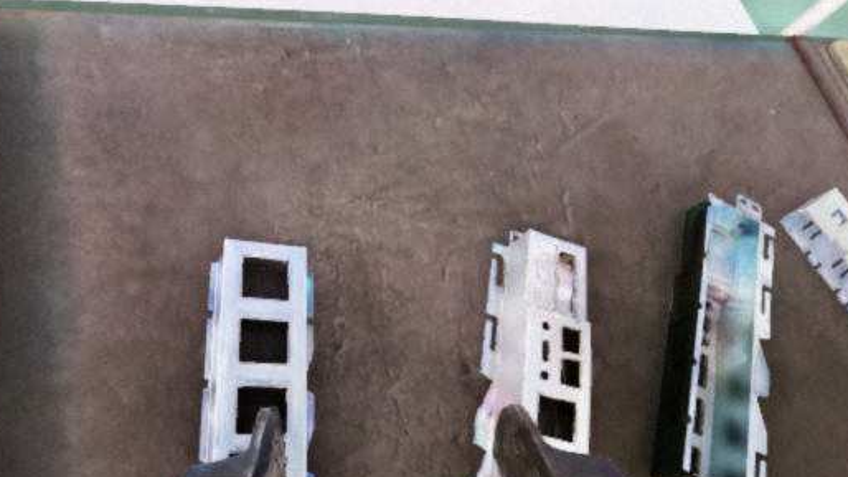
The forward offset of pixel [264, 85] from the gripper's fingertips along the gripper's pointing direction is five inches.
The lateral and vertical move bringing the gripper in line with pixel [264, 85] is two inches left and three inches up.
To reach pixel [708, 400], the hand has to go right.
